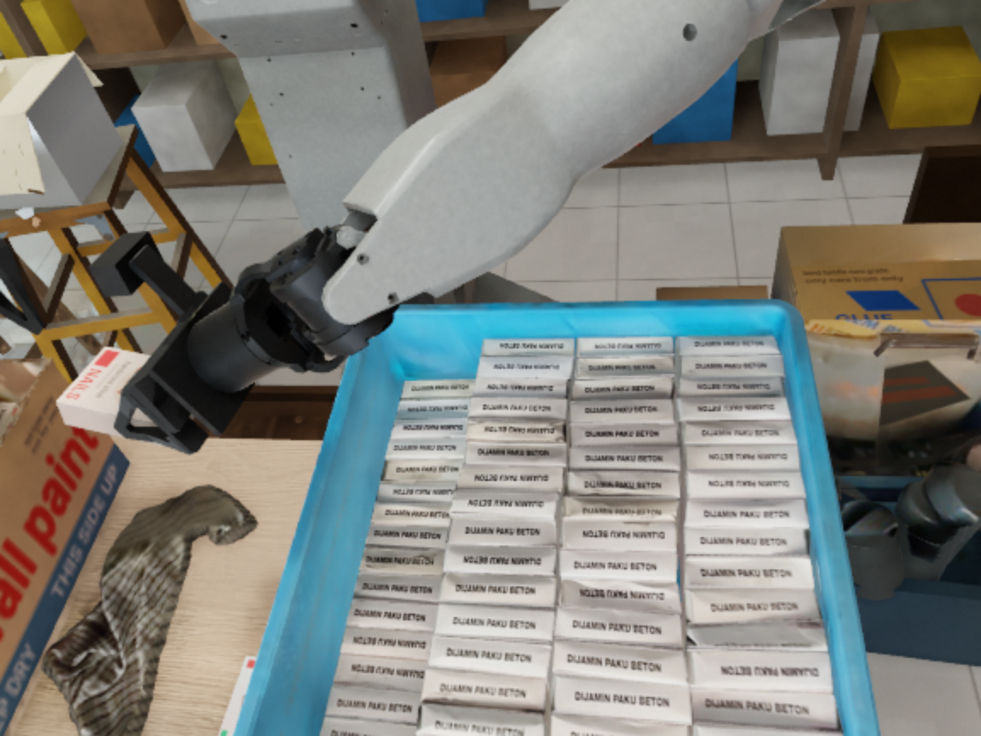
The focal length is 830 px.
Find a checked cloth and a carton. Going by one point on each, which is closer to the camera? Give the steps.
Checked cloth: pixel (136, 604), depth ≈ 94.2 cm
Carton: pixel (55, 109), depth ≈ 150.0 cm
Compare the depths: 94.2 < 150.0
Closer: checked cloth
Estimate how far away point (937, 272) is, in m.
1.36
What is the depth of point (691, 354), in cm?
79.1
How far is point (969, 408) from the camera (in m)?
1.43
